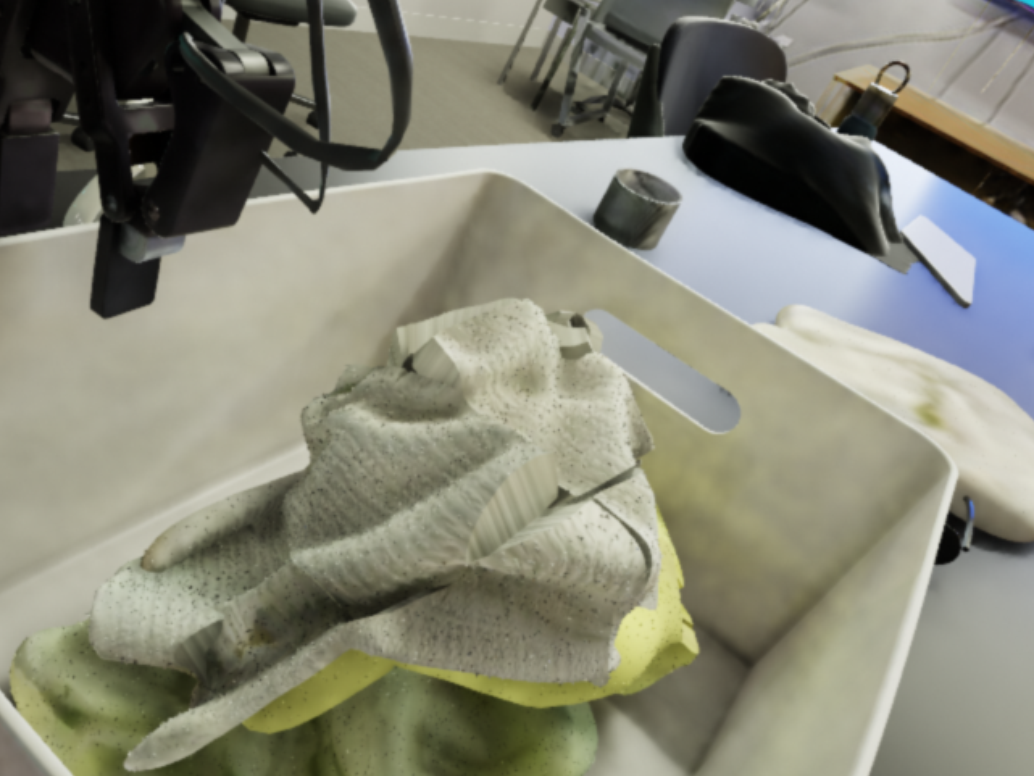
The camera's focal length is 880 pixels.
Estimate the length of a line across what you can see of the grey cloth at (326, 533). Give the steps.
Real size ≈ 19.7 cm
Edge pixels: (114, 572), (646, 476)
Size in pixels = √((646 - 114)² + (572 - 476)²) = 541 px
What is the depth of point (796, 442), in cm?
45.2
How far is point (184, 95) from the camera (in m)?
0.235
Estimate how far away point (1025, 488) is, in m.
0.730
